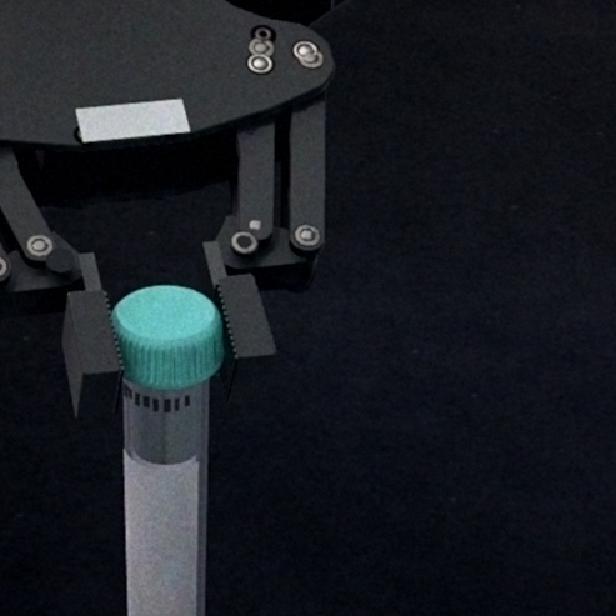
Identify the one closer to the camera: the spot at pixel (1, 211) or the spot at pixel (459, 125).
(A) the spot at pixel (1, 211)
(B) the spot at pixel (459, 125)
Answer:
A
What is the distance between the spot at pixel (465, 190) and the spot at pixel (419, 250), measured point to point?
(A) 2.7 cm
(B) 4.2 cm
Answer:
B
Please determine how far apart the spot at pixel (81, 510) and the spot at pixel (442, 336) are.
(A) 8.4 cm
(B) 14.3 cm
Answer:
B
